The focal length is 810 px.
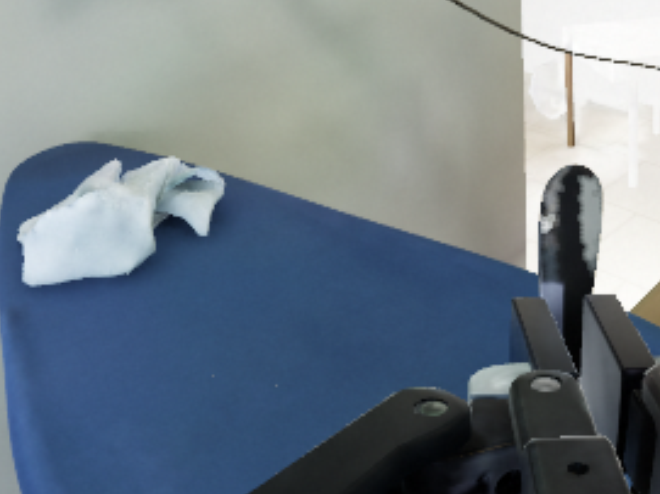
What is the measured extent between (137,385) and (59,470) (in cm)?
6.9

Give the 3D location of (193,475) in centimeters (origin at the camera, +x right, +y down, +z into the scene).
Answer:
(-6.5, 10.6, 36.5)

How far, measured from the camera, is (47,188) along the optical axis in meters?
0.662

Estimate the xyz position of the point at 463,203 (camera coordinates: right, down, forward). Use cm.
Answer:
(20.0, -6.7, 119.8)

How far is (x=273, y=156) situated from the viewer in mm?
938

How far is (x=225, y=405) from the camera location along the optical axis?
406 mm

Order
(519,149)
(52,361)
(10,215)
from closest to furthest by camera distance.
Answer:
(52,361) < (10,215) < (519,149)

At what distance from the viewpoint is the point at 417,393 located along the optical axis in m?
0.121

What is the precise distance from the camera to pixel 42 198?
0.647m

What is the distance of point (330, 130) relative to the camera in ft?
3.215

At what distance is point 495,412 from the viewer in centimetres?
12.4

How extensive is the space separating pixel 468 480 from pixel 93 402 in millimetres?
340

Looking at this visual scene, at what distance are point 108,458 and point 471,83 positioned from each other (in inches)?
34.16

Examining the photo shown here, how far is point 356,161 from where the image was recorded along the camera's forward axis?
1.027 m

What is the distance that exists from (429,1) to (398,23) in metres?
0.061

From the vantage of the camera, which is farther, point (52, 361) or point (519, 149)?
point (519, 149)

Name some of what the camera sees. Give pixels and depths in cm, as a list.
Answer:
- white cloth [79, 234]: 50.2 cm
